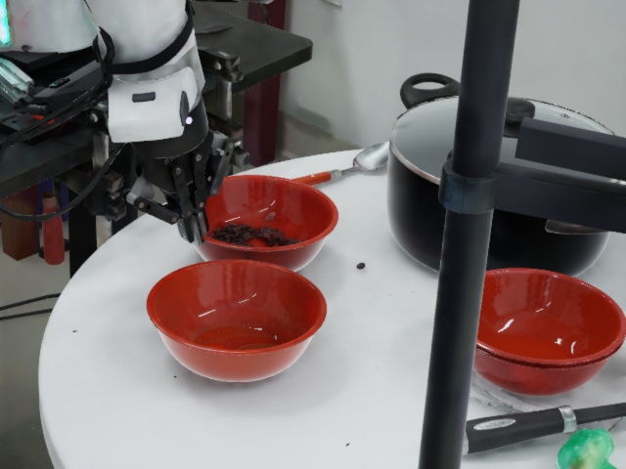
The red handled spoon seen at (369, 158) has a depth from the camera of 1.76 m.
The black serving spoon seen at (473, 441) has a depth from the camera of 1.26 m.
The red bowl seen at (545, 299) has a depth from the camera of 1.43 m.
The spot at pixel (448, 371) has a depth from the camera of 0.94 m.
